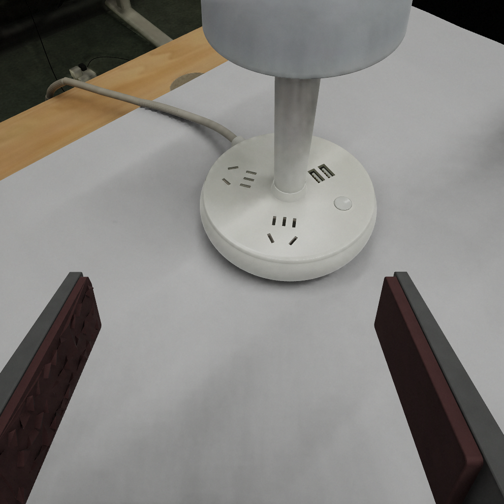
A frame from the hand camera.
Prompt: Where is the white table lamp near (313, 200) left-right relative to the gripper fingers, and how far in centimeters? Positive means right.
Response: 4.4

Prompt: Where is the white lamp power cord left-right relative to the gripper fingers, and how far in centimeters? Positive means right.
Response: -14.5

Prompt: Where is the spot at (122, 335) left-right relative to the gripper fingers, and how far in centimeters? Count right as positive.
Response: -7.5

Prompt: Where is the spot at (183, 441) left-right relative to the gripper fingers, and how far in centimeters? Count right as positive.
Response: -3.2

Prompt: Where is the spot at (431, 233) left-right relative to the gripper fingers, and how far in centimeters? Positive means right.
Response: 13.0

Prompt: What is the remaining forward travel for the fingers to reach the white lamp power cord in centimeters?
Response: 30.8

